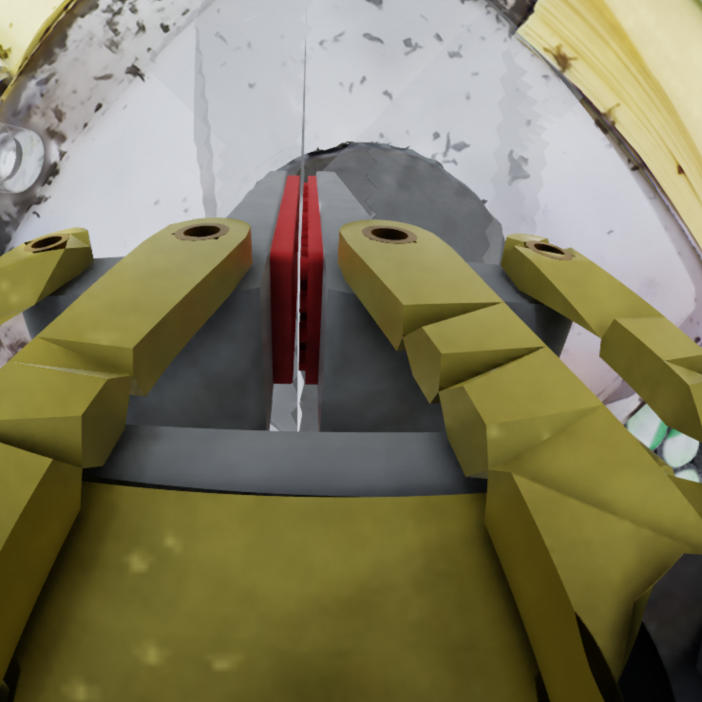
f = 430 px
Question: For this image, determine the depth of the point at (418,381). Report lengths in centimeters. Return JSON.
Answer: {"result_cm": 3.0}

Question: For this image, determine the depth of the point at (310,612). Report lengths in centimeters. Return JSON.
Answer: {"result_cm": 1.6}

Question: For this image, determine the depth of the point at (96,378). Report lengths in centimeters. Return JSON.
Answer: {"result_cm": 2.1}

